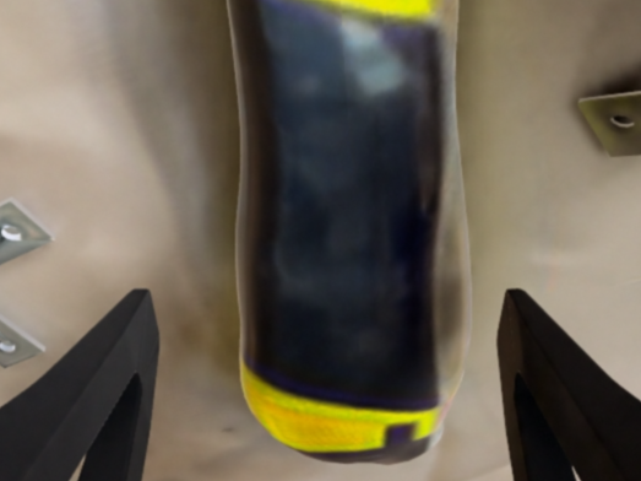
distance from the surface at (246, 277) to the surface at (381, 237) is roughly 1.2 in
From the viewpoint of this photo, the surface at (20, 421) is 3.9 in away.
The distance from the camera to the surface at (343, 37) is 4.3 in.
The nearer to the camera, of the surface at (423, 447) and the surface at (407, 108), is the surface at (407, 108).
The distance of the surface at (310, 243) from the surface at (407, 108) is about 1.3 in.
The straight-line distance between the surface at (343, 37) and the surface at (20, 421) is 2.6 in.
